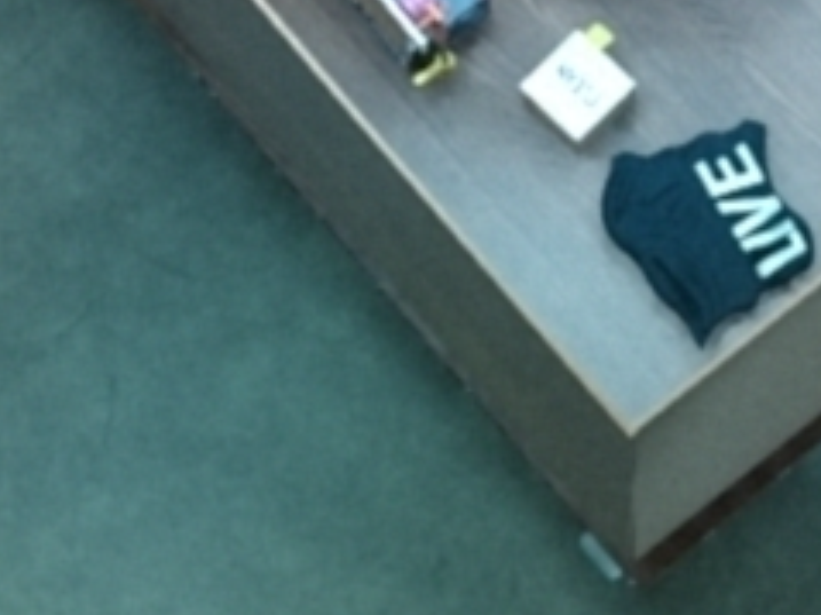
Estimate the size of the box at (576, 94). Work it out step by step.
Real span ≈ 11.8 cm
Edge pixels: (546, 125), (611, 60)
Span in the image = √((611 − 546)² + (125 − 60)²) = 92 px
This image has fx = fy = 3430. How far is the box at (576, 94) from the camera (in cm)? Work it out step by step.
Depth = focal length × real span / span in the image = 3430 × 11.8 / 92 = 439.9 cm
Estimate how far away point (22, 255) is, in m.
5.35
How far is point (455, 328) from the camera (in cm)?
426.0
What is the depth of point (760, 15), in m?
4.52
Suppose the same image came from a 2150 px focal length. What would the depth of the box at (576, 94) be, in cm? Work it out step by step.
Depth = focal length × real span / span in the image = 2150 × 11.8 / 92 = 275.8 cm
